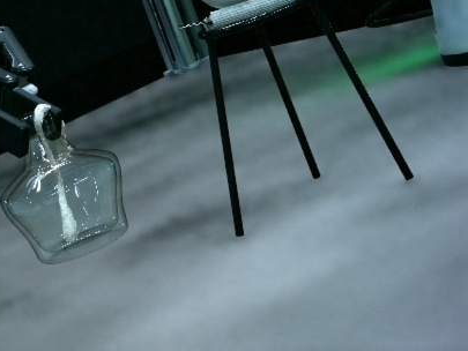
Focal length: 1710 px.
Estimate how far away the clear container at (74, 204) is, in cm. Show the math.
Physical size ≈ 7.9 cm
Opposite edges: (28, 142), (105, 245)
Apparent size = √((105 - 28)² + (245 - 142)²) = 129 px
Distance from the camera = focal length · physical size / apparent size = 1710 · 7.9 / 129 = 104.7 cm
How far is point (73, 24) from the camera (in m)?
1.971
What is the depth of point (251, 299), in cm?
92.5
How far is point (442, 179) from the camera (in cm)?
102.7
